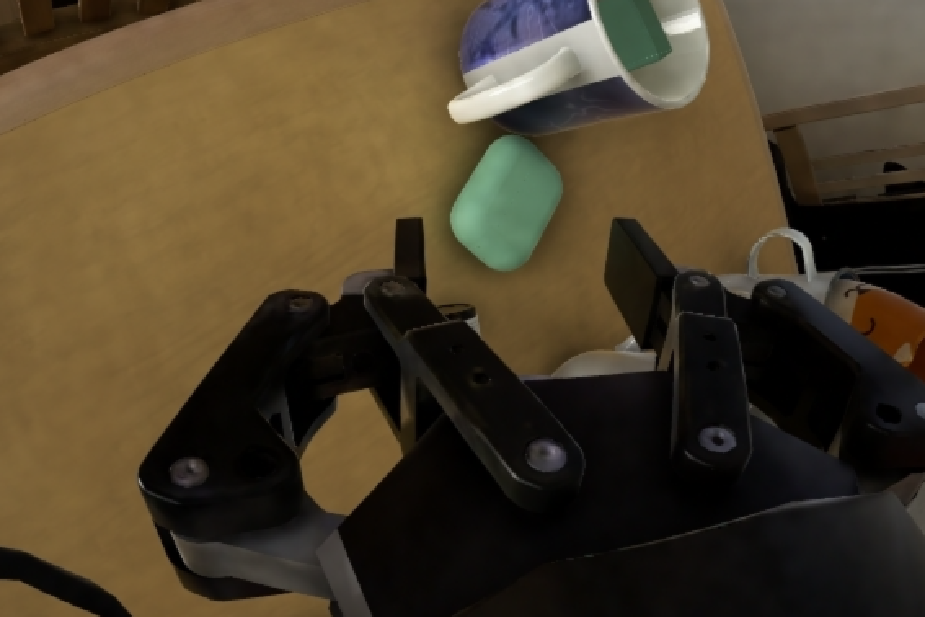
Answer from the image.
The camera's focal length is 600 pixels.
**Question:** is the mint green earbud case thinner than 10 centimeters across
Answer yes or no.
**Answer:** Yes.

**Question:** In this picture, how far from the camera is the mint green earbud case? Round it.
**Answer:** About 26 centimeters.

